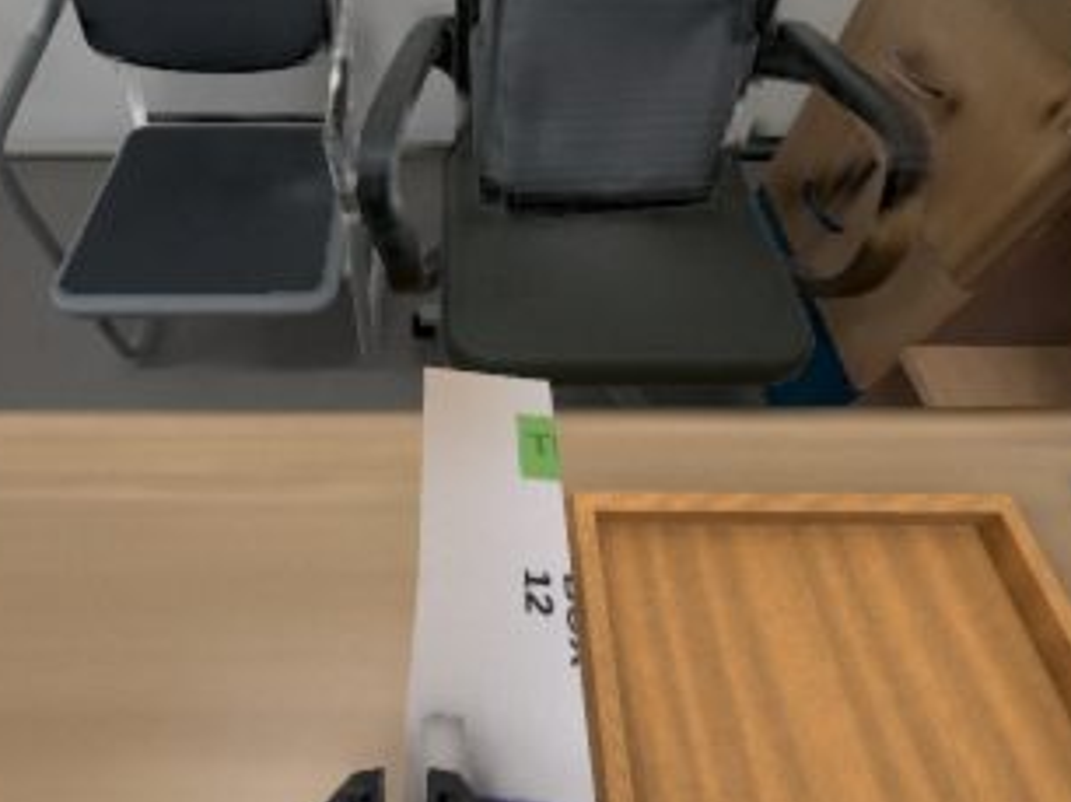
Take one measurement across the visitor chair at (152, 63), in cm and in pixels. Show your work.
Physical size ≈ 47.4 cm
Opposite edges: (14, 63), (352, 63)
Size in pixels = 352 − 14 = 338 px
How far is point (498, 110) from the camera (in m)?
0.78
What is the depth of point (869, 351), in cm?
86.9
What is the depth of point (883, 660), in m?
0.24
